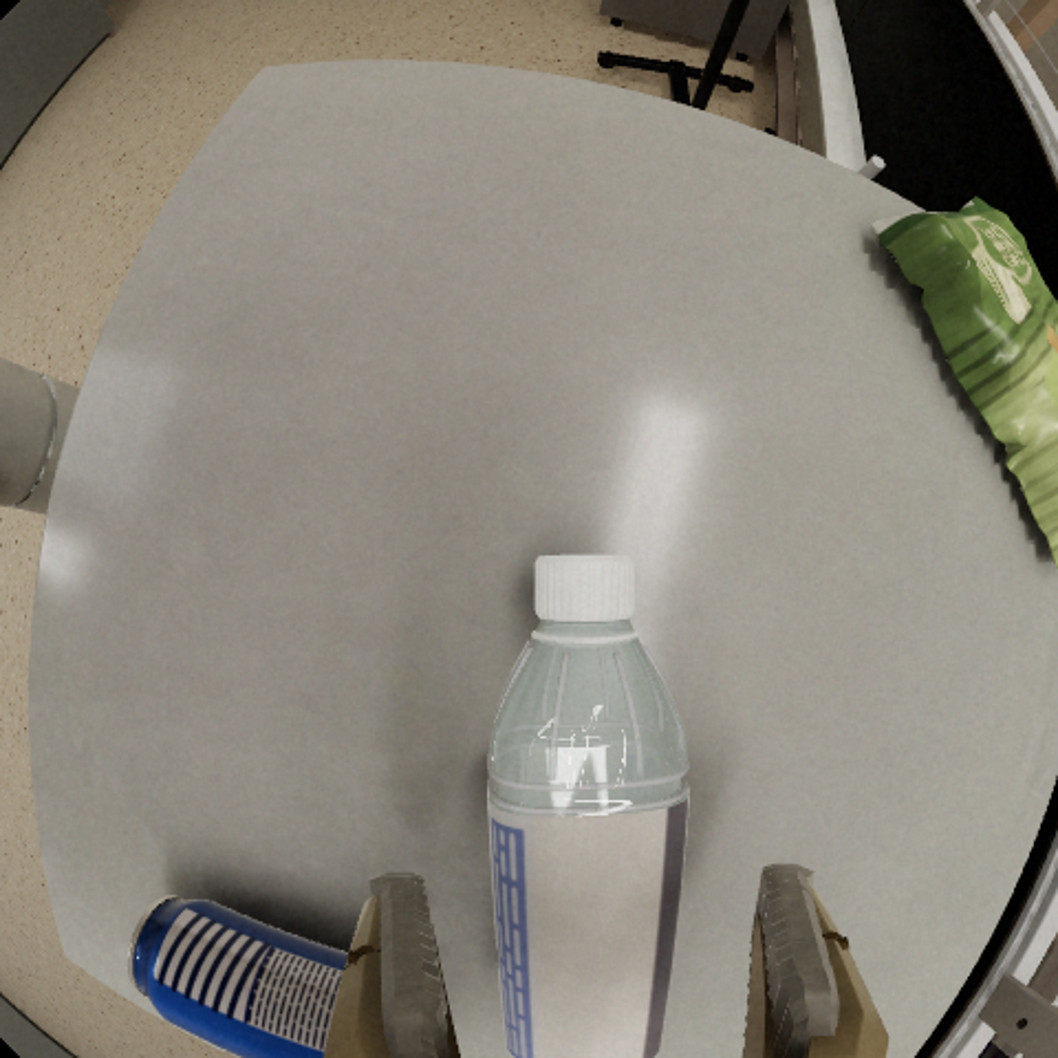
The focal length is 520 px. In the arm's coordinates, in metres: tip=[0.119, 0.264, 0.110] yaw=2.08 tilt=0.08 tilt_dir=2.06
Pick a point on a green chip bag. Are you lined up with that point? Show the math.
Green chip bag: pixel (1054, 441)
Spot straight below the gripper: (580, 840)
Error right in the picture ≈ 0.244 m
Error up in the picture ≈ 0.164 m
Picture right, in the arm's axes = (cos(yaw), sin(yaw)) = (cos(2.08), sin(2.08)) = (-0.487, 0.873)
Picture up, in the arm's axes = (-sin(yaw), cos(yaw)) = (-0.873, -0.487)
Move = error right × picture right + error up × picture up = 0.244 × (-0.487, 0.873) + 0.164 × (-0.873, -0.487) = (-0.262, 0.133) m
New position = tip + move = (0.119, 0.264) + (-0.262, 0.133) = (-0.143, 0.397) m
Length of the move = √((-0.262)² + 0.133²) = 0.294 m
Lined up (within 0.02 m)? 0.294 ≥ 0.02, so no
